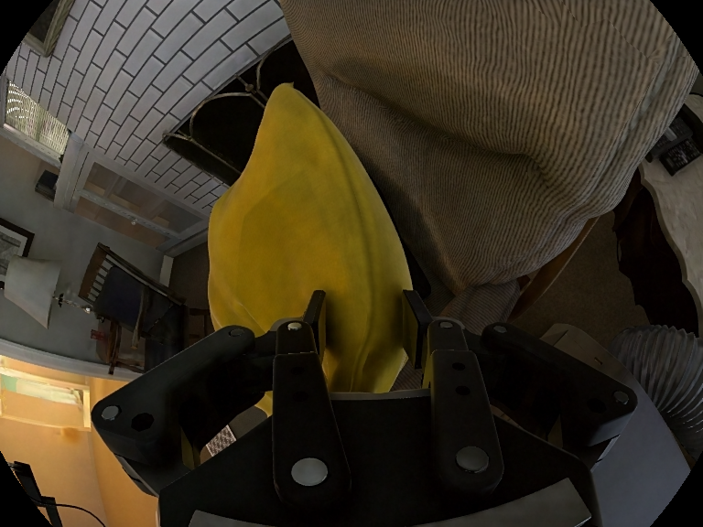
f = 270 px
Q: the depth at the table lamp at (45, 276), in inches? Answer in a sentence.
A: The distance from the camera to the table lamp at (45, 276) is 32.4 in.
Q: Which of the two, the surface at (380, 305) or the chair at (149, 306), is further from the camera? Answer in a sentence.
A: Between the surface at (380, 305) and the chair at (149, 306), the one lying at greater depth is the chair at (149, 306).
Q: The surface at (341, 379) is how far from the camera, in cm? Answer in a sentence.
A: The estimated depth of the surface at (341, 379) from the camera is 8.2 cm.
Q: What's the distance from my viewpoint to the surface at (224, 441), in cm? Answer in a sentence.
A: The surface at (224, 441) is at a depth of 72.1 cm.
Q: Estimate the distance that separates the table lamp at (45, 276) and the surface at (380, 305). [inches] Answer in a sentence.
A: The vector from the table lamp at (45, 276) to the surface at (380, 305) has a length of 72.4 in.
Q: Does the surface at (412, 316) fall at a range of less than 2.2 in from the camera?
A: no
